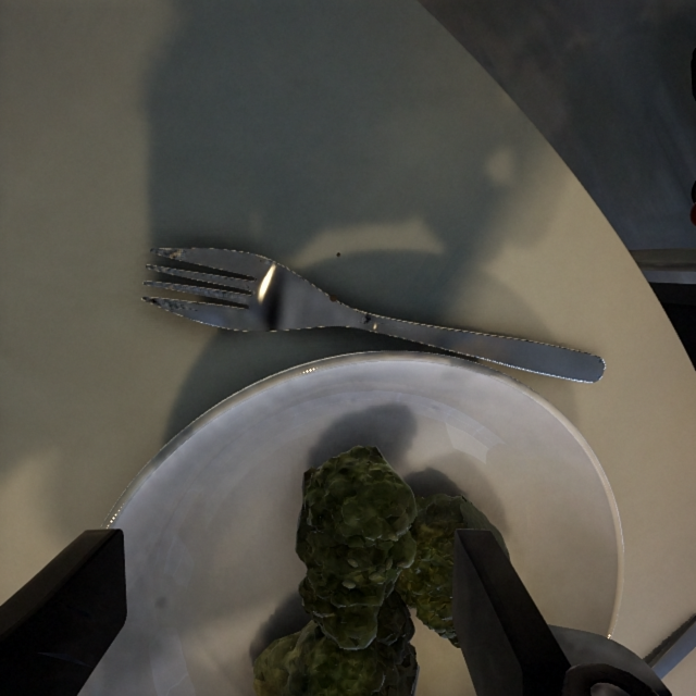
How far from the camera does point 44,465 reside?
17.0cm

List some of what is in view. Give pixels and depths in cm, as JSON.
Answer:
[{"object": "silver fork", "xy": [275, 296], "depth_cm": 17.4}, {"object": "broccoli floret", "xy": [339, 496], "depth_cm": 14.8}]

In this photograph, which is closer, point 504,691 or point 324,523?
point 504,691

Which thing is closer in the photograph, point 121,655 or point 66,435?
point 121,655

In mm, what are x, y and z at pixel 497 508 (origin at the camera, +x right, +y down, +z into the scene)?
(62, 67, 195)

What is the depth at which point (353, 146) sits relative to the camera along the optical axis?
0.173 metres

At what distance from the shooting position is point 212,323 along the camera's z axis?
16.5 cm

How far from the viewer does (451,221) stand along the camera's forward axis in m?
0.186

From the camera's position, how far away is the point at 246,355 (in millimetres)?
178

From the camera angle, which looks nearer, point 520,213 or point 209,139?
point 209,139

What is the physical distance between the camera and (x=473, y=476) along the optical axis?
0.632 ft

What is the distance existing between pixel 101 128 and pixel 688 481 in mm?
300

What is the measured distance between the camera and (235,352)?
0.177 m

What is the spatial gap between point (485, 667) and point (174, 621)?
0.448 feet

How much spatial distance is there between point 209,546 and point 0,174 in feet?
0.479

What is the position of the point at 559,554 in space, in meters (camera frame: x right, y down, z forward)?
(0.083, 0.081, 0.183)

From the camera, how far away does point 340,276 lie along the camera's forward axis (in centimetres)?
18.1

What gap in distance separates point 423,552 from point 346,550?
0.101ft
